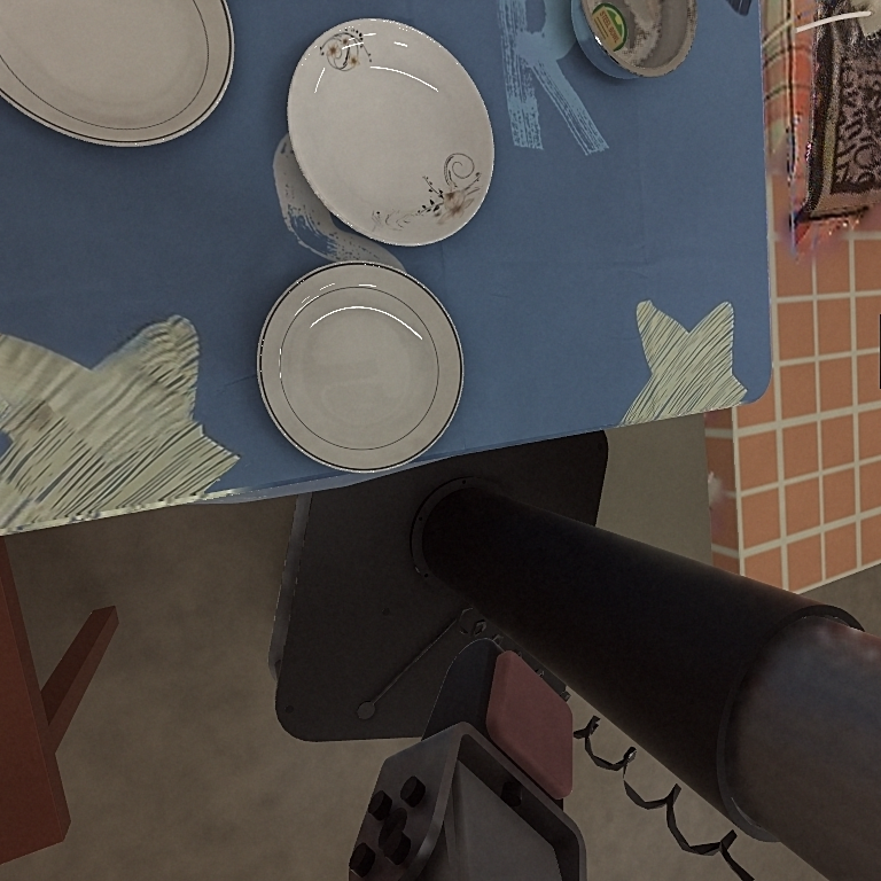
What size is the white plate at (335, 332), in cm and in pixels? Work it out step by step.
Physical span ≈ 17.2 cm
Edges: (360, 260), (360, 472)
Span in the image = 472 − 260 = 212 px
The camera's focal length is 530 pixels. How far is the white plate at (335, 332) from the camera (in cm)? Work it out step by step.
Depth = focal length × physical span / span in the image = 530 × 17.2 / 212 = 43.0 cm
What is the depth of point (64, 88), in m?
0.361
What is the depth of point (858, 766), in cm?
27.7
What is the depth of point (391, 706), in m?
0.861
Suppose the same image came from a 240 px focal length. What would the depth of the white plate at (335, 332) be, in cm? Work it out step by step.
Depth = focal length × physical span / span in the image = 240 × 17.2 / 212 = 19.5 cm
